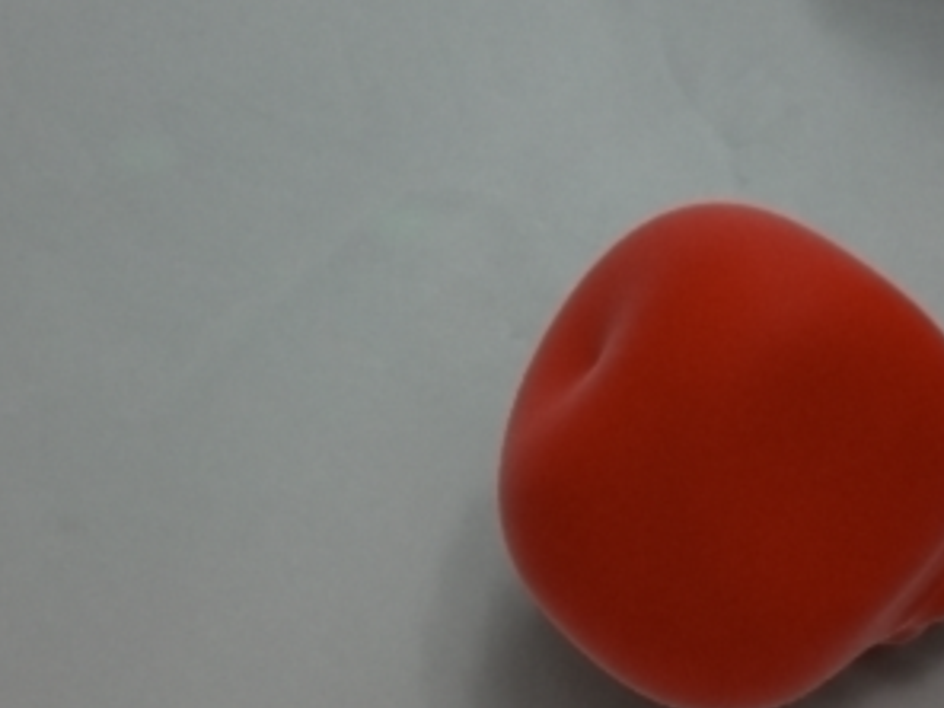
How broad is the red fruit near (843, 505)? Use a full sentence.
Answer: The breadth of the red fruit near (843, 505) is about 7.6cm.
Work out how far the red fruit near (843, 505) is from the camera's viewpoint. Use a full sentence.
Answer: The red fruit near (843, 505) is at a depth of 36.3cm.
